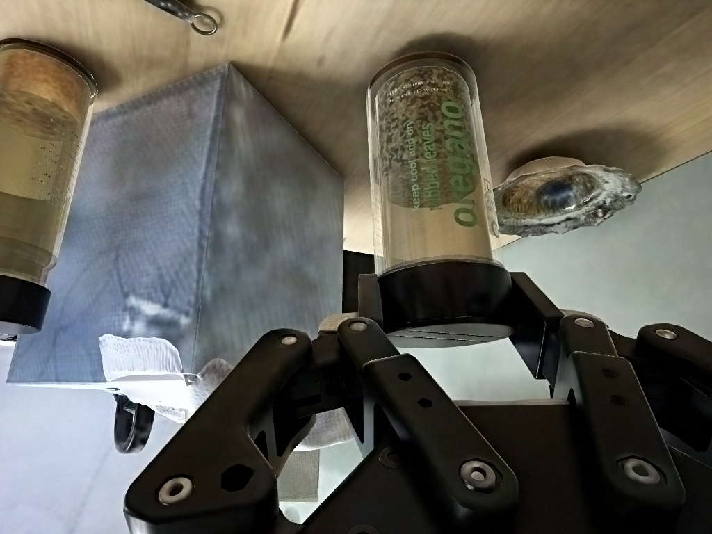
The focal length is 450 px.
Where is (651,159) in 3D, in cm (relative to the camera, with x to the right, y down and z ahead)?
(17.0, -6.2, 25.6)

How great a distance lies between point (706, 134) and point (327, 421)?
0.813 ft

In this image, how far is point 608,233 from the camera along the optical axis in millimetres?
308

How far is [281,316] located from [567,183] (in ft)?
0.641

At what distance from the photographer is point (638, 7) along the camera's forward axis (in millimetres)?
161

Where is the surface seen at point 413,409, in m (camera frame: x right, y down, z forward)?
(0.011, 0.026, 0.082)

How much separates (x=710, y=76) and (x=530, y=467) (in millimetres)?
205

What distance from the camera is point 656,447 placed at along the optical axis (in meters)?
0.073

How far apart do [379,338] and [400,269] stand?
38 mm

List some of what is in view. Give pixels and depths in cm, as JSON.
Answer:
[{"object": "whisk", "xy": [184, 12], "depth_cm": 16.1}, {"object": "spice jar", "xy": [410, 220], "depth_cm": 15.0}, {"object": "white tissue", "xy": [159, 359], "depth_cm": 15.3}, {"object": "small dish", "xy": [569, 190], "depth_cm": 28.0}]

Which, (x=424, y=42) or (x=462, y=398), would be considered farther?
(x=462, y=398)

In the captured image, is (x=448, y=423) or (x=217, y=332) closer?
(x=448, y=423)

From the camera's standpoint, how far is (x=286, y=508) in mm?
905

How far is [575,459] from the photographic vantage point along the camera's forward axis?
80 mm

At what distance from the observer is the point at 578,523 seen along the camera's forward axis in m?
0.068

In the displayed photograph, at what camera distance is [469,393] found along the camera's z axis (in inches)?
16.64

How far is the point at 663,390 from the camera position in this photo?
115 millimetres

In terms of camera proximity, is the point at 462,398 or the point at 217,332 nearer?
the point at 217,332
